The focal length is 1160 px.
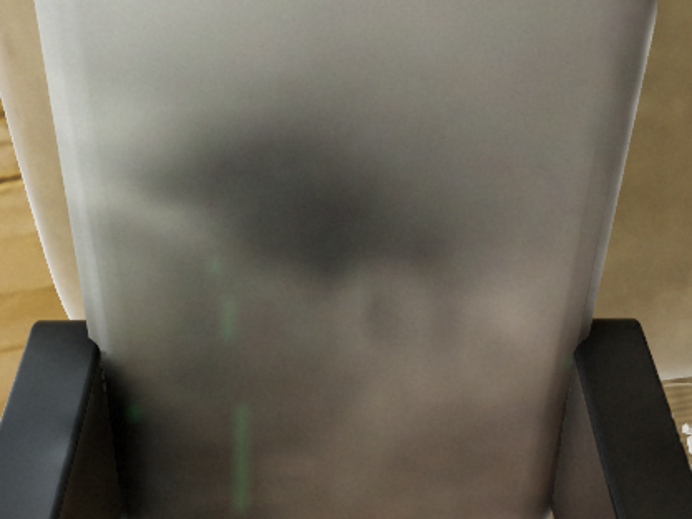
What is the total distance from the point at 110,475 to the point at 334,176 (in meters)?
0.038

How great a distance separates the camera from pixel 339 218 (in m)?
0.098

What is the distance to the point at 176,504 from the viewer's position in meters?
0.115

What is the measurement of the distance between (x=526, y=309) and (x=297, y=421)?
0.95 inches

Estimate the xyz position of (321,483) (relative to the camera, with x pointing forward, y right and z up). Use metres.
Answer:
(0.114, -0.002, -0.022)

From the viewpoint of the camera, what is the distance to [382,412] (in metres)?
0.109

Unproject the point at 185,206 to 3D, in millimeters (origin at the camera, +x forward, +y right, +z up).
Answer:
(97, -14, 4)

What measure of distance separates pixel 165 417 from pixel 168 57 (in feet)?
0.118

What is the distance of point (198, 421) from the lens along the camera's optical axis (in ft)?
0.359

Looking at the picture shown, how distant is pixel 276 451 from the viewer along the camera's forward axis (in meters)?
0.111

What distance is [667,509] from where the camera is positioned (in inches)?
3.57

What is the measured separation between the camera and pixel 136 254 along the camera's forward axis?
100mm

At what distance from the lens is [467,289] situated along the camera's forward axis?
10.2cm

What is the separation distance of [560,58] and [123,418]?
0.171 ft

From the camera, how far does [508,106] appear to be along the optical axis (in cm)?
9.3

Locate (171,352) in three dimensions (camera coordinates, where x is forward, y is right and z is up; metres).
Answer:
(0.105, -0.016, -0.008)

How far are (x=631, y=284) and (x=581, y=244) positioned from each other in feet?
0.356
